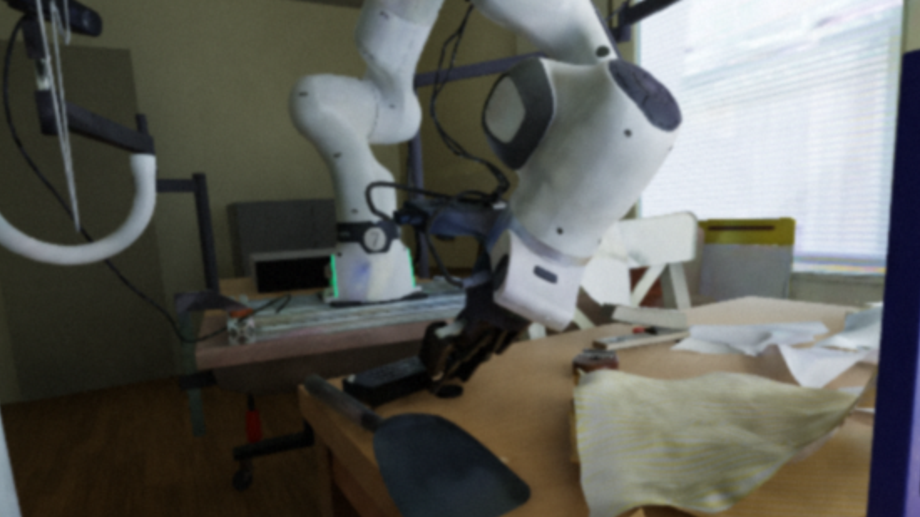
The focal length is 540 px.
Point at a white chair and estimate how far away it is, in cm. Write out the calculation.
Position in the image: (666, 256)
Opposite edges: (629, 268), (694, 258)
Apparent size = sqrt((694 - 629)^2 + (268 - 258)^2) = 66 px
Actual size ≈ 12.6 cm
Distance from the camera = focal length * actual size / apparent size = 540 * 12.6 / 66 = 103.1 cm
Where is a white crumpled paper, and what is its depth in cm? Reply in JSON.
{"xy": [825, 365], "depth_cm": 54.7}
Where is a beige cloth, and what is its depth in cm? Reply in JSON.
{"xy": [666, 455], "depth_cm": 35.2}
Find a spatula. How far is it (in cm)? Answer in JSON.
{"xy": [420, 474], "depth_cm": 37.7}
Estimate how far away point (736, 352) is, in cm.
69.1
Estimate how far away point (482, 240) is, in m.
0.497
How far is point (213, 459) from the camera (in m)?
2.242
